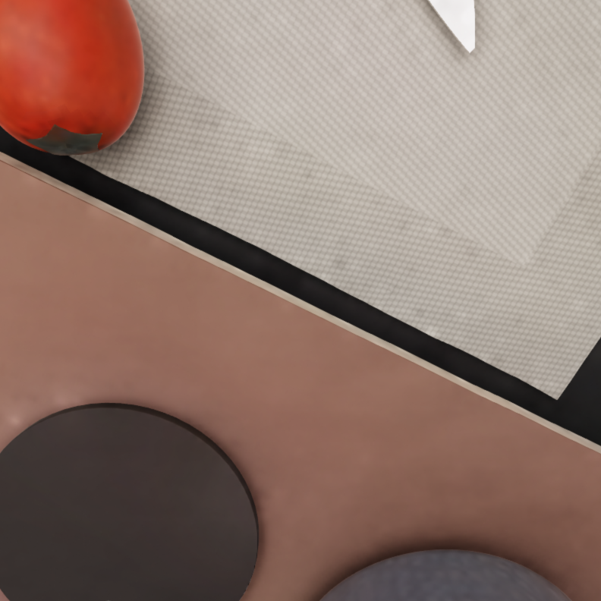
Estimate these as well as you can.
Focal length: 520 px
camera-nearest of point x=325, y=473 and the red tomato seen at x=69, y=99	red tomato seen at x=69, y=99
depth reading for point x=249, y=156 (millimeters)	197
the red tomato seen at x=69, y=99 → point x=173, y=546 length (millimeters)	149
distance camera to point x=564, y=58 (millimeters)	188
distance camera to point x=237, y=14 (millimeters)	186
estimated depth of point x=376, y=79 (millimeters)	190
